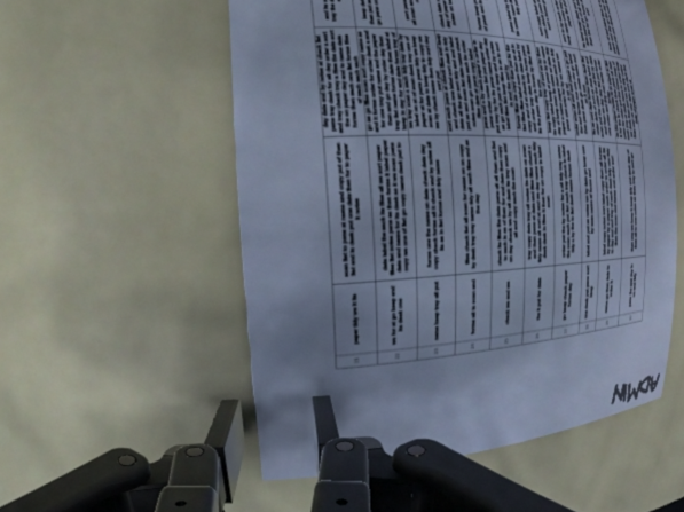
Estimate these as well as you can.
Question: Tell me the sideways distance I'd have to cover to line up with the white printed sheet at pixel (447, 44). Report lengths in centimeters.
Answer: right 6.6

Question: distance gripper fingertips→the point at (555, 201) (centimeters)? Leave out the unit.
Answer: 14.2

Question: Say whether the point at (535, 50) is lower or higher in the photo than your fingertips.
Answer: higher

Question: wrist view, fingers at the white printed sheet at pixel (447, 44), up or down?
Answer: up

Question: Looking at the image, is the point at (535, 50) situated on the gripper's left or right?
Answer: right

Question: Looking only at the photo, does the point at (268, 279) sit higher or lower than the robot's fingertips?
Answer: higher

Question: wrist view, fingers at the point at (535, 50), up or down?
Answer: up

